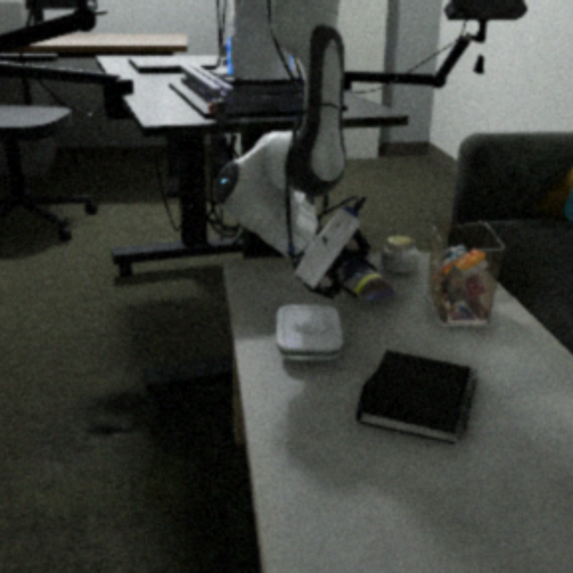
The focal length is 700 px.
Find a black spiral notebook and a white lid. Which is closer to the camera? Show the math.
Black spiral notebook: pixel (408, 394), depth ≈ 99.6 cm
White lid: pixel (301, 343), depth ≈ 111.8 cm
Depths: 99.6 < 111.8
Closer to the camera: black spiral notebook
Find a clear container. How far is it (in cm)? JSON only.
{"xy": [458, 295], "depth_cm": 121.8}
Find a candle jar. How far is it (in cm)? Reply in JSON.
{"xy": [394, 255], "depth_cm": 145.1}
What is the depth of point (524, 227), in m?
1.785
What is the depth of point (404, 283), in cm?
142.2
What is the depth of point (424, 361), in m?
1.086
